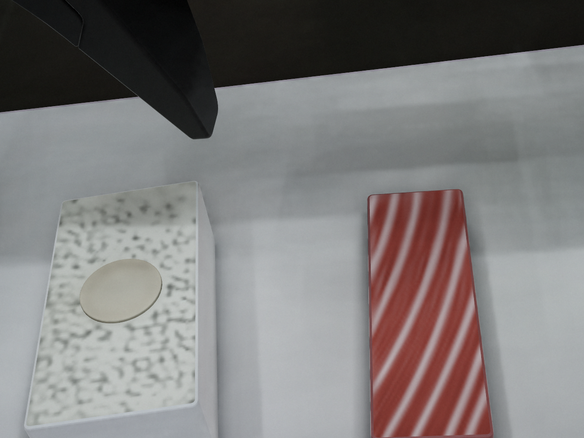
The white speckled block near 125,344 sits 19.7 cm from the camera.
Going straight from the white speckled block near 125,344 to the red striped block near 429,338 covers 6.7 cm.
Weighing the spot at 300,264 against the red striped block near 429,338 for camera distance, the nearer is the red striped block near 429,338.
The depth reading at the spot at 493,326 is 21.5 cm.
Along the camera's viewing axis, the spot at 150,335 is 19.7 cm out.
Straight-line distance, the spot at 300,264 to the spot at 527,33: 13.3 cm.
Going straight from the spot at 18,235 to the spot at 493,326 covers 13.8 cm.
